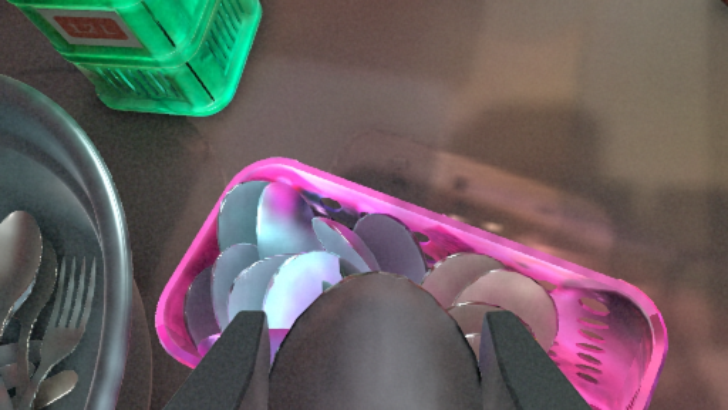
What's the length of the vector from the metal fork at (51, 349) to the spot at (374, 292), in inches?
Approximately 14.1 in.
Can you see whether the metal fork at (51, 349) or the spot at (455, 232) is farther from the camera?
The metal fork at (51, 349).
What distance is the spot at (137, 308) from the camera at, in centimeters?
Approximately 37.9 cm.
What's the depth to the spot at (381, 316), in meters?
Approximately 0.116 m.
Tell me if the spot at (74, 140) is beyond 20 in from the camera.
No.
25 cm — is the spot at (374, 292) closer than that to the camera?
Yes.
